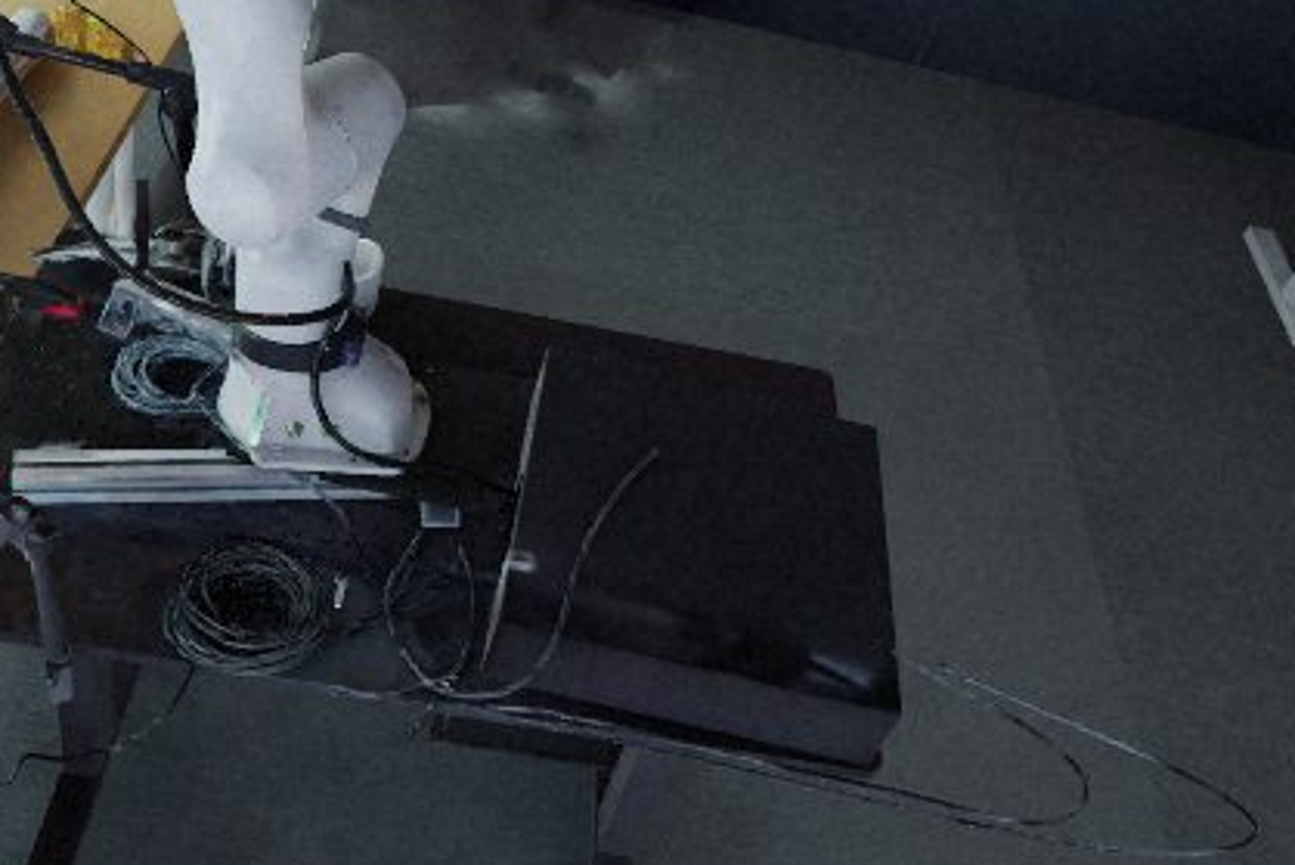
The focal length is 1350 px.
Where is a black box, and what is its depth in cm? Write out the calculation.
Location: (714, 637)
Edge pixels: (511, 510), (892, 597)
Size in pixels = sqrt((892 - 511)^2 + (597 - 510)^2) = 391 px
Actual size: about 40.1 cm
Depth = focal length * actual size / size in pixels = 1350 * 40.1 / 391 = 138.5 cm
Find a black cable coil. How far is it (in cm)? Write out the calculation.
Location: (314, 618)
Edge pixels: (182, 576), (318, 644)
Size in pixels = sqrt((318 - 182)^2 + (644 - 576)^2) = 152 px
Actual size: about 14.9 cm
Depth = focal length * actual size / size in pixels = 1350 * 14.9 / 152 = 132.3 cm
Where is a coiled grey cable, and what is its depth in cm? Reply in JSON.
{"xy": [165, 401], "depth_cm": 146.1}
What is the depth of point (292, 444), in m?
1.41
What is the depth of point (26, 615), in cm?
127.6
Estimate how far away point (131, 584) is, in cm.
132.4
